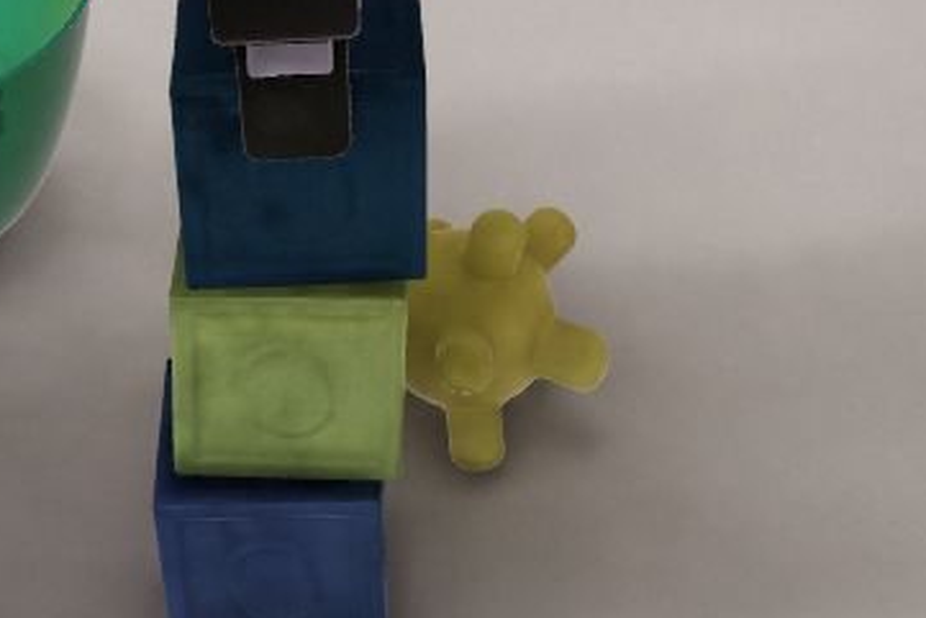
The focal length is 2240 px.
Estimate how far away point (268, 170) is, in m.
0.481
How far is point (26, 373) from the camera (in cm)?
65.0
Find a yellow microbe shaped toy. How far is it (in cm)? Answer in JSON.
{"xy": [457, 342], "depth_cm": 56.8}
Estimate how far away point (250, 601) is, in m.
0.542
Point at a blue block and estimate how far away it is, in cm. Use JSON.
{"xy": [244, 560], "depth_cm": 53.4}
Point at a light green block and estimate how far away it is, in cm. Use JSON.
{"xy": [298, 373], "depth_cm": 50.8}
